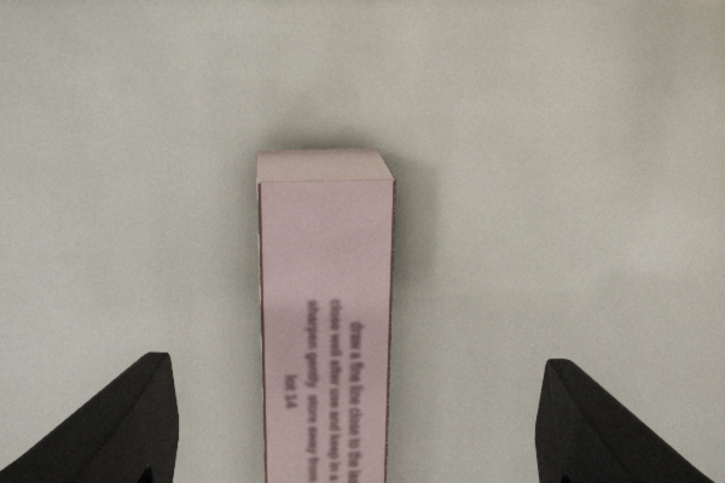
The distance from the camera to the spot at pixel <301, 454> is 14.6 centimeters.
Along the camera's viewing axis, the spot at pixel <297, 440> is 14.5 centimeters out.
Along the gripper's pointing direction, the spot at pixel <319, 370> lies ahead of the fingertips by 1.9 centimeters.
